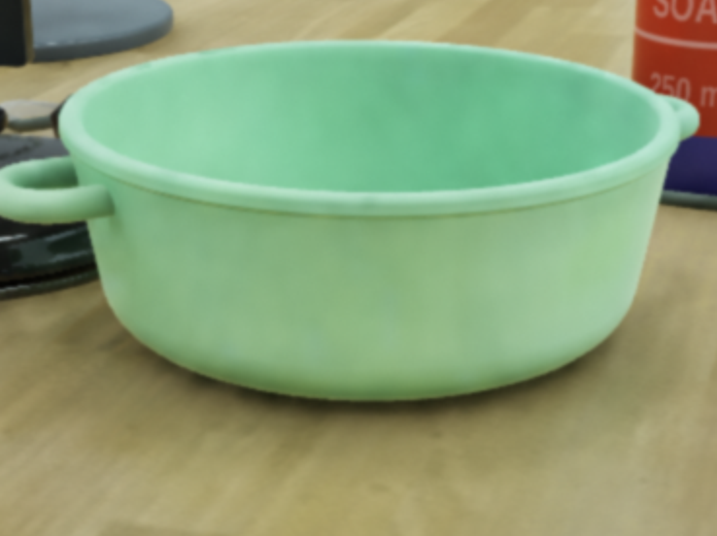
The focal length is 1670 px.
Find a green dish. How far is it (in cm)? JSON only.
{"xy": [269, 160], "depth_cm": 48.7}
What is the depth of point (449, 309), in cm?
36.6
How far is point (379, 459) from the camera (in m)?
0.358
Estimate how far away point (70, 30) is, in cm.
71.2
